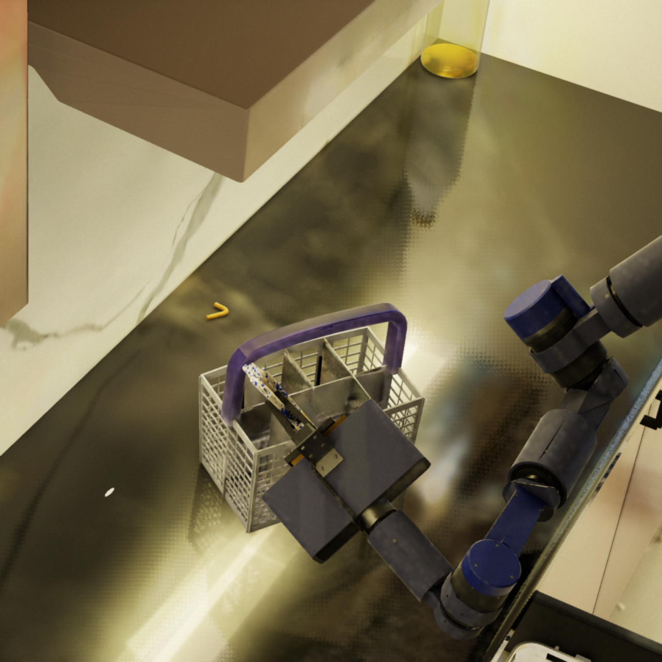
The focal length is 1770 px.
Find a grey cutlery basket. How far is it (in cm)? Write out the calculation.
Pixel: (248, 437)
Endpoints: (204, 466), (403, 350)
Apparent size = sqrt((403 - 204)^2 + (466 - 350)^2) = 230 px
Real size: about 25.6 cm
Distance = focal length * real size / apparent size = 1770 * 25.6 / 230 = 197.0 cm
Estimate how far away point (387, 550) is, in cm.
172.1
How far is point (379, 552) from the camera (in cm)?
173.2
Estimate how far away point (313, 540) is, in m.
1.737
